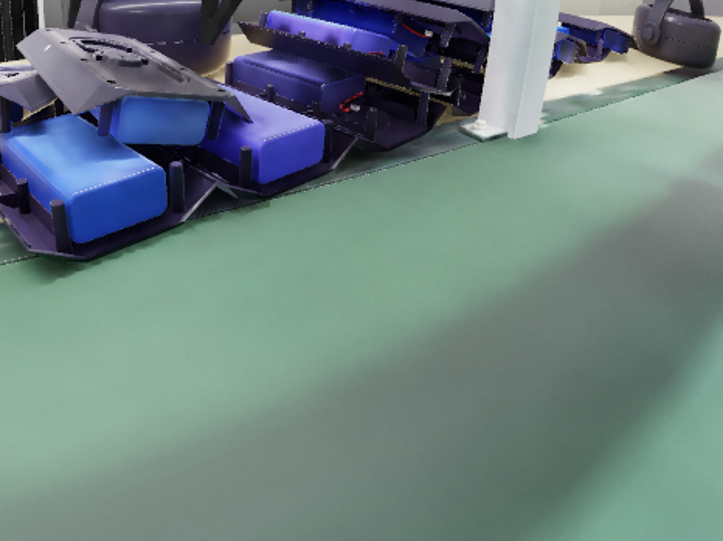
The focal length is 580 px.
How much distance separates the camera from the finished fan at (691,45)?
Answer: 76.7 cm
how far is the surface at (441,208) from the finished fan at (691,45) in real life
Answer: 71.4 cm
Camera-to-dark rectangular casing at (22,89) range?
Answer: 26.9 cm
